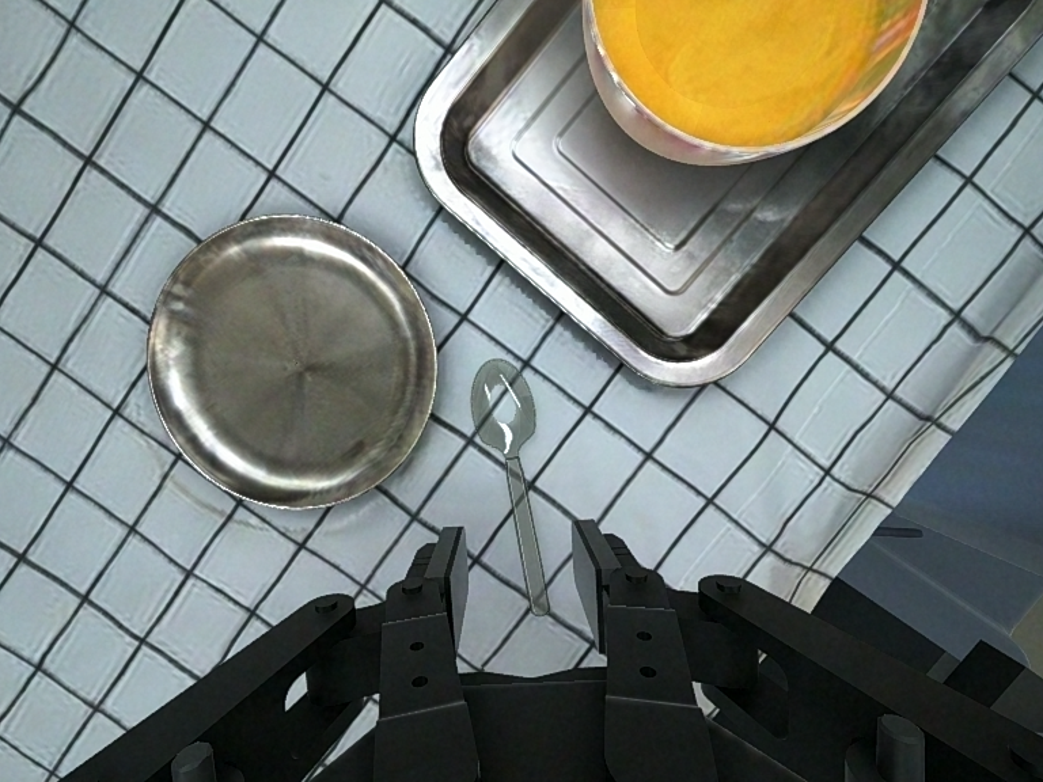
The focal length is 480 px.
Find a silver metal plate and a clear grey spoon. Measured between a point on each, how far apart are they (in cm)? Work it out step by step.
Silver metal plate: at (321, 334), depth ≈ 23.4 cm
Clear grey spoon: at (488, 375), depth ≈ 23.4 cm
Difference in the image plane ≈ 8.4 cm
Depth difference = 23.4 - 23.4 = 0.0 cm
Distance = √(difference in the image plane² + depth difference²) = √(8.4² + 0.0²) = 8.4 cm
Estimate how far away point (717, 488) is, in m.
0.24
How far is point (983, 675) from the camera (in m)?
0.24
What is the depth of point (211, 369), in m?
0.24
